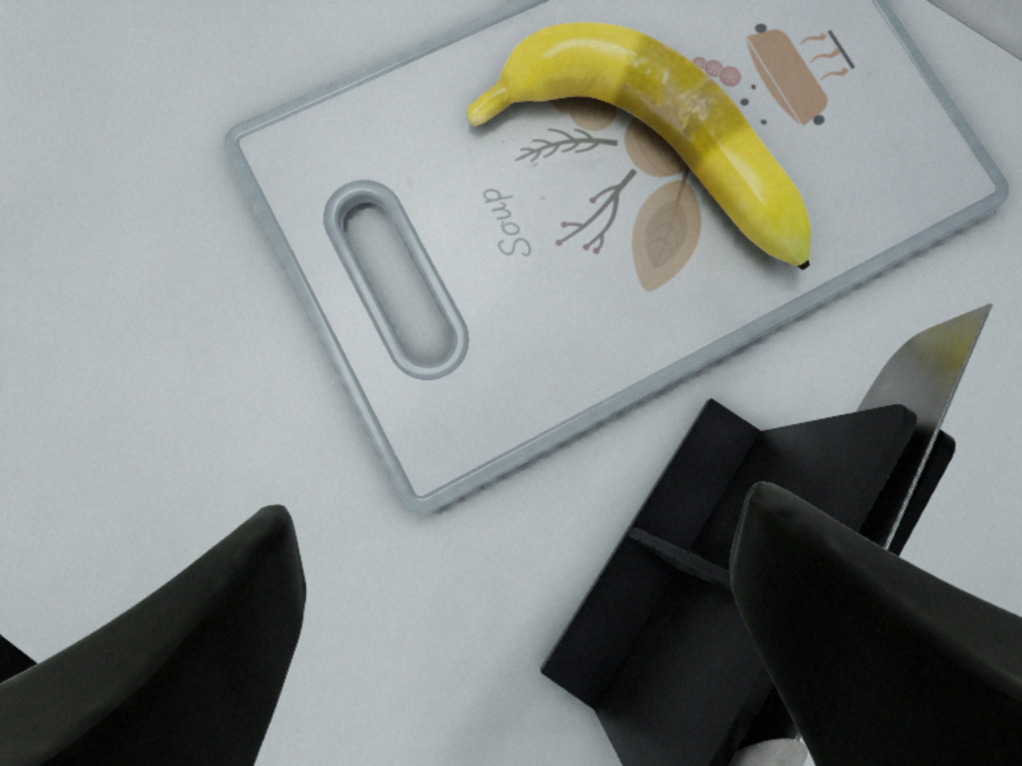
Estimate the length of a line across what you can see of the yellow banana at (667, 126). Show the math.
Real size ≈ 15.2 cm
Edges: (508, 57), (792, 181)
Size in pixels = sqrt((792 - 508)^2 + (181 - 57)^2) = 310 px
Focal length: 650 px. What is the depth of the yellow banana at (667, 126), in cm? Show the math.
Distance = focal length * real size / size in pixels = 650 * 15.2 / 310 = 31.9 cm
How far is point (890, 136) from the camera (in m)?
0.35
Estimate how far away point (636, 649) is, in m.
0.30
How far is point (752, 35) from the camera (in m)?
0.36
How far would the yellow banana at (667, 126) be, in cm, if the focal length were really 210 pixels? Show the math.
Distance = focal length * real size / size in pixels = 210 * 15.2 / 310 = 10.3 cm
